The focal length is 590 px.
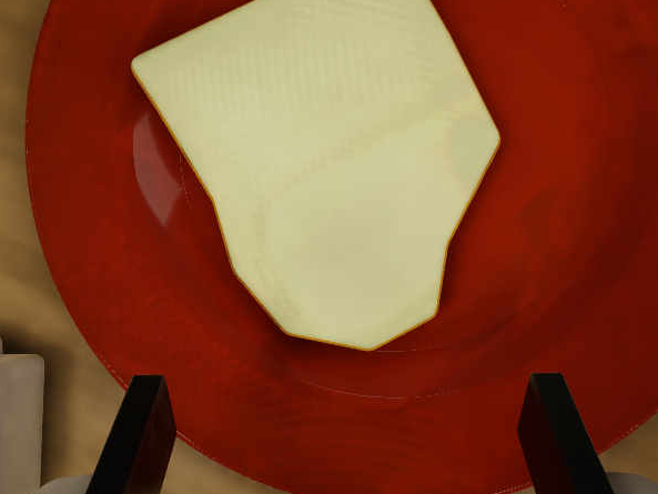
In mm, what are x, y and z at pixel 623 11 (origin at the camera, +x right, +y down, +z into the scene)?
(102, -82, 206)

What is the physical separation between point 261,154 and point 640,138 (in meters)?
0.131

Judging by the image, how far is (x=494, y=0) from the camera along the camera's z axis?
0.711 ft

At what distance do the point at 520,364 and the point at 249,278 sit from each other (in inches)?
3.83

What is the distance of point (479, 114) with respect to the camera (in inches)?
7.56

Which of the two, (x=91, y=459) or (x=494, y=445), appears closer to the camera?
(x=494, y=445)

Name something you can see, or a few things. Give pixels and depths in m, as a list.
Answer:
- bread slice toy (335, 111): 0.193 m

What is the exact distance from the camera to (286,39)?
0.633ft

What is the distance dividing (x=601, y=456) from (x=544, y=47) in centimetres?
15.0

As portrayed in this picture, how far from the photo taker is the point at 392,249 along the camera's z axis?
0.192 m

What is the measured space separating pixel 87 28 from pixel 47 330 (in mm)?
112

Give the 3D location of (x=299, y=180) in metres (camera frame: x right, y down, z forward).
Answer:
(-0.010, -0.022, 0.193)

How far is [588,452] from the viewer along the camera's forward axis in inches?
4.65

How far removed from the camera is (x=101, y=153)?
0.212 m

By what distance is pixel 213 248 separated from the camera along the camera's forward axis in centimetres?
21.9

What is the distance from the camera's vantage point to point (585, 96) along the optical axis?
0.213 metres

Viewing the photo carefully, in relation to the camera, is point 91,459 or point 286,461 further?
point 91,459
